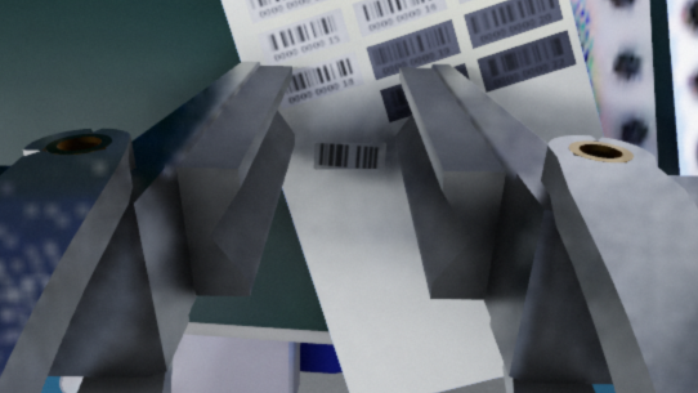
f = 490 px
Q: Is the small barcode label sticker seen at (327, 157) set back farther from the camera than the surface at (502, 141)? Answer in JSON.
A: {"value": true}
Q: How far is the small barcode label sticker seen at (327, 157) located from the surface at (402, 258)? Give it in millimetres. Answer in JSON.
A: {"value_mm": 33}
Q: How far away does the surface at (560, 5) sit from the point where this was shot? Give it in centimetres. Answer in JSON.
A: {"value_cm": 11.9}
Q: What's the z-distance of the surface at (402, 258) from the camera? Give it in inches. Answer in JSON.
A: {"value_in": 5.1}
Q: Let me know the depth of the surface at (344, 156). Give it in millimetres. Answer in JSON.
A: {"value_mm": 124}
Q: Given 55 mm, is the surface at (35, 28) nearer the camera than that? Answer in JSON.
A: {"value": false}
